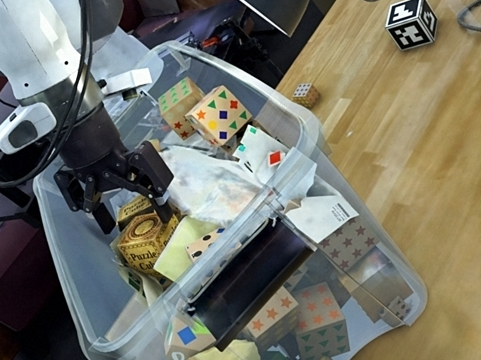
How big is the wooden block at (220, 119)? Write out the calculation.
Actual size: about 6.6 cm
Edges: (201, 99), (234, 134)
Size in the image = sqrt((234 - 201)^2 + (134 - 99)^2) = 48 px
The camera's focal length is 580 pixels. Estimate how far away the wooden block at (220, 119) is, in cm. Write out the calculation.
Distance = focal length * actual size / size in the image = 580 * 6.6 / 48 = 79.8 cm
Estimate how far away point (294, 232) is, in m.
0.531
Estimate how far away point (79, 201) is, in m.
0.747
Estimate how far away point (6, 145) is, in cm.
63.3
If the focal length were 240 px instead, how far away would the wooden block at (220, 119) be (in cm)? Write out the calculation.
Distance = focal length * actual size / size in the image = 240 * 6.6 / 48 = 33.0 cm
